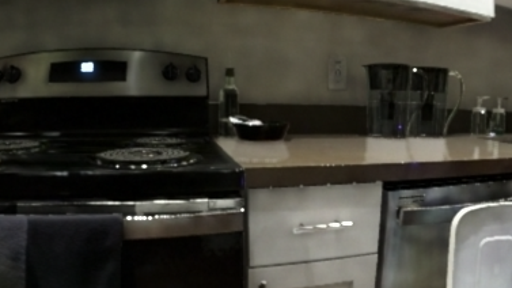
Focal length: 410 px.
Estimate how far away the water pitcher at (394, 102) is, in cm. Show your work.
Real span ≈ 25.7 cm
Edge pixels: (394, 62), (394, 138)
Span in pixels = 138 - 62 = 76 px
Depth = focal length * real span / span in pixels = 410 * 25.7 / 76 = 138.6 cm
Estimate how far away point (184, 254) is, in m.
0.715
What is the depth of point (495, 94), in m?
1.701
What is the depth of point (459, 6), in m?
1.226
